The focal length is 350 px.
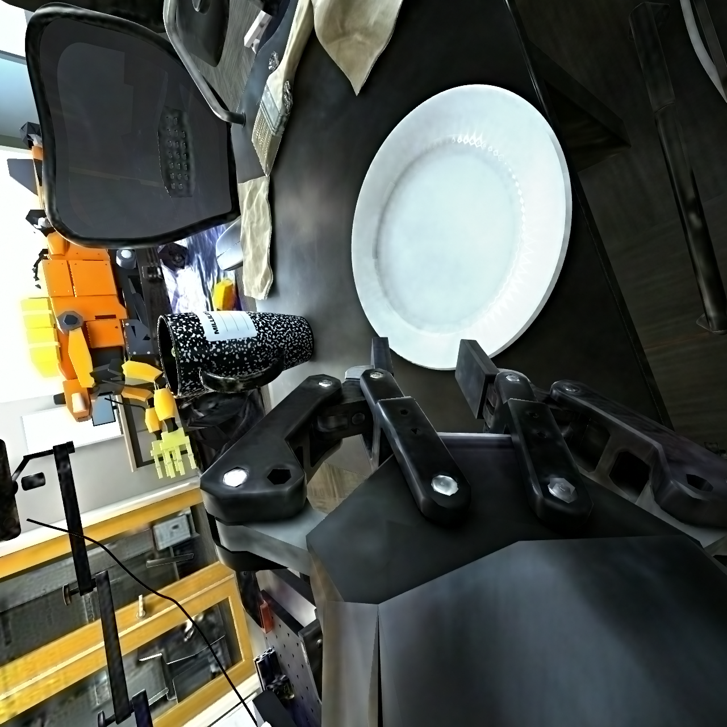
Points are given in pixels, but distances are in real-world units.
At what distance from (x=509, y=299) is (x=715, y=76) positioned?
78.1 centimetres

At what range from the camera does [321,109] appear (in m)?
0.349

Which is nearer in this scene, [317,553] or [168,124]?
[317,553]

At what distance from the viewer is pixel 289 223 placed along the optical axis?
1.414 feet

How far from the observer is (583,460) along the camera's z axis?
122 millimetres

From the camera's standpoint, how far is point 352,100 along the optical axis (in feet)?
1.023

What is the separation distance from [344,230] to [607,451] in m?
0.306

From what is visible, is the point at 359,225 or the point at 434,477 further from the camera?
the point at 359,225

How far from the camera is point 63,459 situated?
2.178 feet

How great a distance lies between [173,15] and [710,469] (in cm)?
63.0

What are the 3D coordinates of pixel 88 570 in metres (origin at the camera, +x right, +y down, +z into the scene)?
(-0.527, 0.397, 0.665)

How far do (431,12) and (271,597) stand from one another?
2.143ft

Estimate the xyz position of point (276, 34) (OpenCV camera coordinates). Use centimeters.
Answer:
(-9.7, -36.8, 38.8)

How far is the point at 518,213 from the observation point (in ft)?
0.692

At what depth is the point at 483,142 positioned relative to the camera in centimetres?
22.0

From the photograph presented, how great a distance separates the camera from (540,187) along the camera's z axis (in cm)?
19.3
